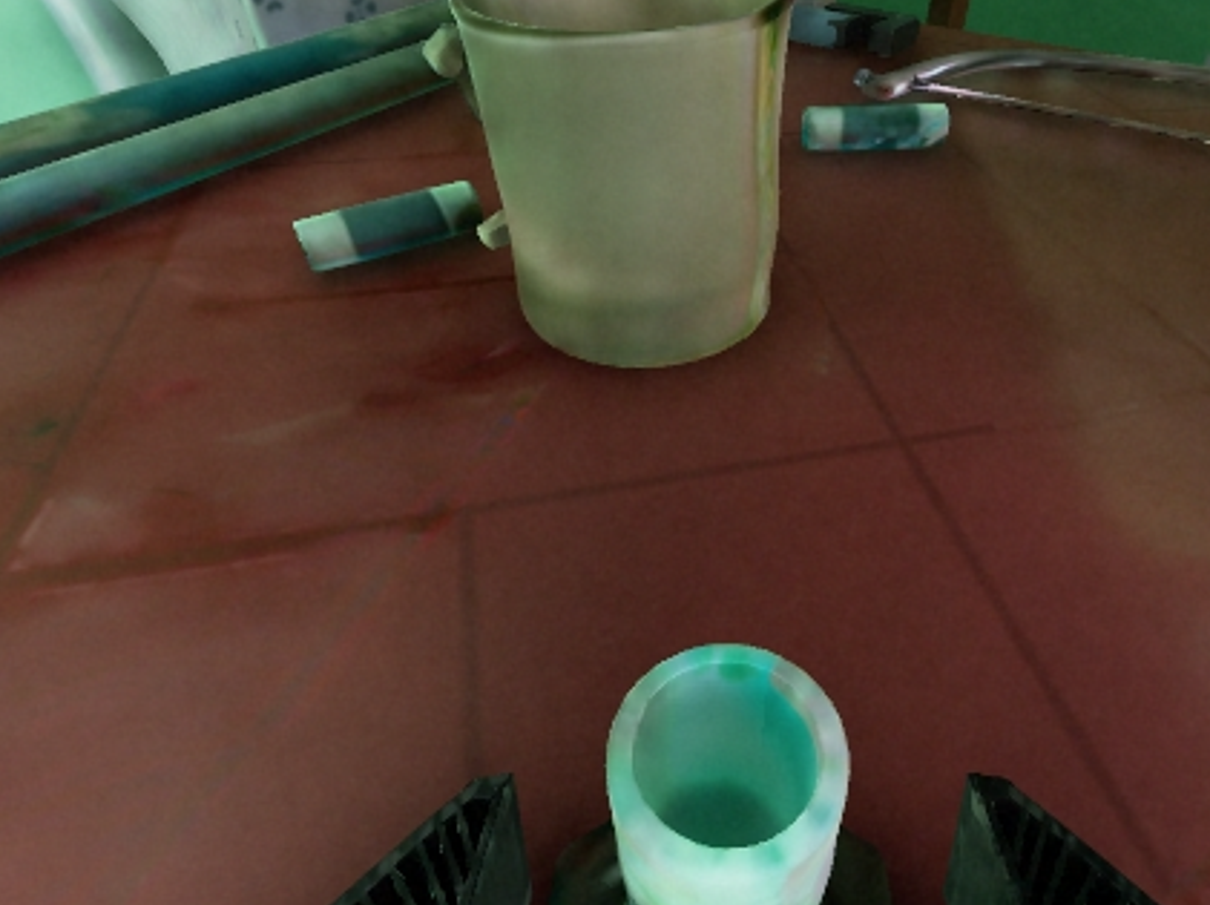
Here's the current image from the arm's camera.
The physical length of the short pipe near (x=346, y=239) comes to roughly 6.9 cm.
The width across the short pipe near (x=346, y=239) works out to 2.1 cm.
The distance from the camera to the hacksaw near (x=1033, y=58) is 47.2 cm.
